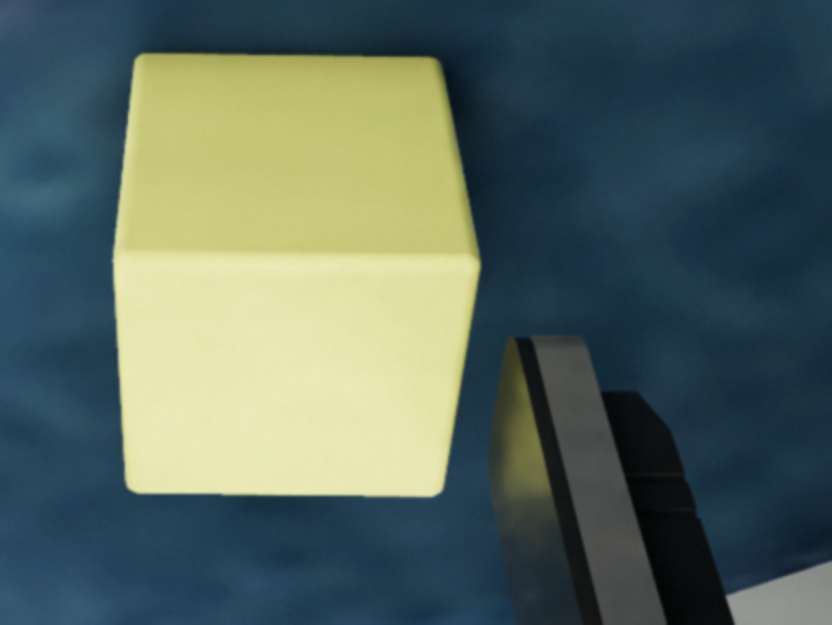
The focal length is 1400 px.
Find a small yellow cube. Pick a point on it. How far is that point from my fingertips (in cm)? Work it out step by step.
Where the fingertips would meet: pixel (207, 411), depth: about 14.2 cm
Small yellow cube: pixel (358, 335), depth: about 13.2 cm
Ahead = object depth - fingertip depth = 13.2 - 14.2 = -1.0 cm
Right of the fingertips: about 1.4 cm
Down from the fingertips: about -0.8 cm
Distance = sqrt(ahead^2 + right^2 + down^2) = sqrt((-1.0)^2 + 1.4^2 + (-0.8)^2) = 1.9 cm
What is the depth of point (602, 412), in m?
0.13
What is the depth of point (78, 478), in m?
0.20
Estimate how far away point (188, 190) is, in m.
0.13
